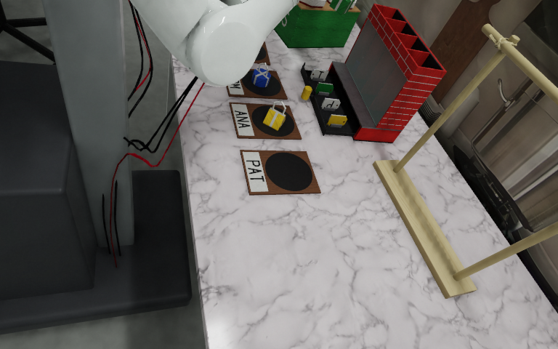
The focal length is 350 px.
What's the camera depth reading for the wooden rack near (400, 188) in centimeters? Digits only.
78.7
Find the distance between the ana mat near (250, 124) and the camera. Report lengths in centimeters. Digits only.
79.5
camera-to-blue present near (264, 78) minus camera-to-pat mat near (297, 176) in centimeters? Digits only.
14.4
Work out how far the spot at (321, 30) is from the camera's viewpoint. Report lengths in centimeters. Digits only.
107.0
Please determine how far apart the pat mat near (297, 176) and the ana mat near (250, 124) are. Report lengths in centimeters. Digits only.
16.9
